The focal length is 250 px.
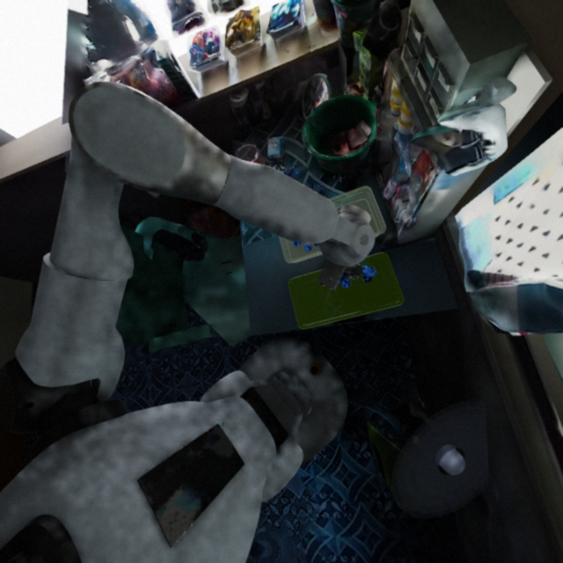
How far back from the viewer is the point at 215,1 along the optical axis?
0.72 m

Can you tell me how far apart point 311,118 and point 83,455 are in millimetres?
953

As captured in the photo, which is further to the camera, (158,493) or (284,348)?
(284,348)

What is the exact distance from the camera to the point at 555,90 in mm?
329

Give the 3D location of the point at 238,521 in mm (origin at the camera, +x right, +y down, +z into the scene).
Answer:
(-53, 299, 316)

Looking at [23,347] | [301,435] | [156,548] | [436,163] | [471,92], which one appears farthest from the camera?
[301,435]

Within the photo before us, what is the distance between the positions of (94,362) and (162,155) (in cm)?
27.9

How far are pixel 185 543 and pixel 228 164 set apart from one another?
1.365 feet

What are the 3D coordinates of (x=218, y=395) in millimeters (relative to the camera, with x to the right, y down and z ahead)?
(-154, 278, 618)

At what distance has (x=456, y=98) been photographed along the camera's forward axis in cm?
36.7

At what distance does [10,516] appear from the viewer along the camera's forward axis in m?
0.24

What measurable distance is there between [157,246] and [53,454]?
1.20 metres

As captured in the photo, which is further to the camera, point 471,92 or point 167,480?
point 471,92

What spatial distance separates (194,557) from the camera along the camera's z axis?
0.832 feet

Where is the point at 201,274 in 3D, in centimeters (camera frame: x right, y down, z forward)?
(-45.8, -4.3, 144.1)

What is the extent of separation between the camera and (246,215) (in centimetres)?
34.7

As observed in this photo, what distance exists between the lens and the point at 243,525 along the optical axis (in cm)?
32.0

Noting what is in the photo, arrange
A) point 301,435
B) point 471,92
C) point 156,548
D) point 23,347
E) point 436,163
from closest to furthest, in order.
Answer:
point 156,548 → point 23,347 → point 471,92 → point 436,163 → point 301,435

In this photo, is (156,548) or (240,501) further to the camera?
(240,501)

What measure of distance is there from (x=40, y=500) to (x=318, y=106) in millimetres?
1024

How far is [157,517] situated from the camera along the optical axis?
0.25 metres

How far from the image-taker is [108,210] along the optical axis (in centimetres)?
29.9

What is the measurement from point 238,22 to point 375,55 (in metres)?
0.47
